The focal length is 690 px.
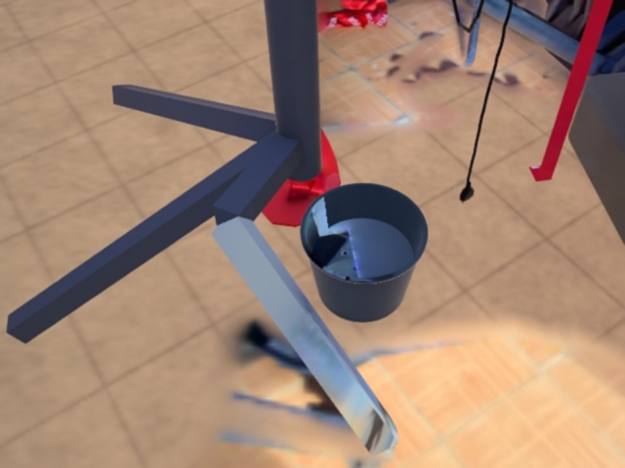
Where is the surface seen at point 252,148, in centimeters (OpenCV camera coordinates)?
(-13.6, -19.4, 156.3)

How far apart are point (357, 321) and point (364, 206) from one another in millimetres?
292

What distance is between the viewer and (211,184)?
1567 millimetres

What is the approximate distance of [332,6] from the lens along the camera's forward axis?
100.08 inches

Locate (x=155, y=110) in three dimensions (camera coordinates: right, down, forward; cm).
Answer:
(-46.1, -36.4, 202.6)

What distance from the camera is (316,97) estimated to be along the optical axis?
1.435 metres

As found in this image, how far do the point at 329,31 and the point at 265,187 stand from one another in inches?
48.92

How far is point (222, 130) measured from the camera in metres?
1.750

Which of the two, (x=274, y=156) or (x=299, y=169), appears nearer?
(x=274, y=156)

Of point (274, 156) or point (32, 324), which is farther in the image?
point (32, 324)

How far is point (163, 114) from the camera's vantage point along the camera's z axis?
1.991m

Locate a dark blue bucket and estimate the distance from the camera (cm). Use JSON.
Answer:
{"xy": [375, 231], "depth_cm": 175.2}

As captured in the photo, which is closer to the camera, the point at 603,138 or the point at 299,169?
the point at 299,169

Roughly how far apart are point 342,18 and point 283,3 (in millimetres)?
1326

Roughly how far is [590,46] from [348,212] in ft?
2.306

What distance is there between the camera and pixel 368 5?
253.2cm

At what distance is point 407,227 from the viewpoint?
1712mm

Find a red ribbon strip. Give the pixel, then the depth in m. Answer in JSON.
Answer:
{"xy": [595, 24], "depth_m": 1.593}

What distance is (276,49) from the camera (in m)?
1.322

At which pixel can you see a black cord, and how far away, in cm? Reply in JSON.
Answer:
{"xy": [467, 190], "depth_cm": 149.4}
